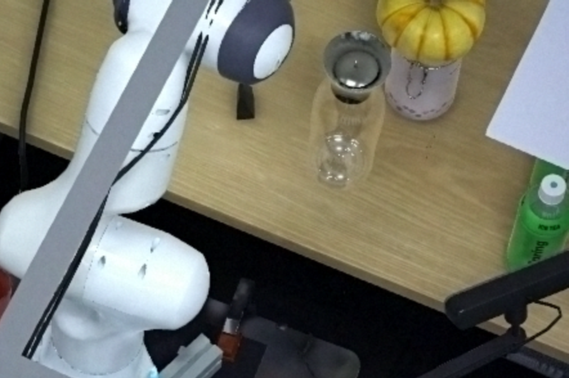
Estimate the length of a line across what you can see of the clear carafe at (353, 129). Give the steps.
Physical size ~ 8.5 cm
Edge pixels: (310, 124), (379, 133)
Apparent size = sqrt((379 - 310)**2 + (133 - 124)**2) = 70 px
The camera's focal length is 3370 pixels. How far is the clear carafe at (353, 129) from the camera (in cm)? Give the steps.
Distance = focal length * physical size / apparent size = 3370 * 8.5 / 70 = 409.2 cm
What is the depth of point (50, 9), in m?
4.33
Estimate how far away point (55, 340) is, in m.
3.98
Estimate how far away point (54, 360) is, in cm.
402.0
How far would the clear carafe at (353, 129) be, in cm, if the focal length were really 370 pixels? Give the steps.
Distance = focal length * physical size / apparent size = 370 * 8.5 / 70 = 44.9 cm
